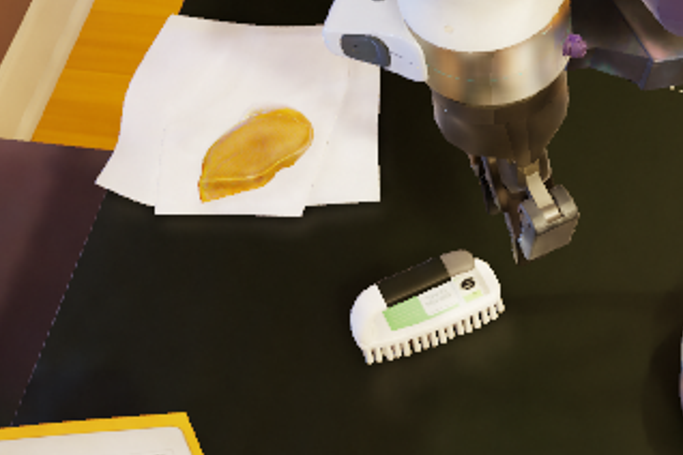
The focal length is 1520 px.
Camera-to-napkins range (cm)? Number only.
122
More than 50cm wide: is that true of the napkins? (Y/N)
N
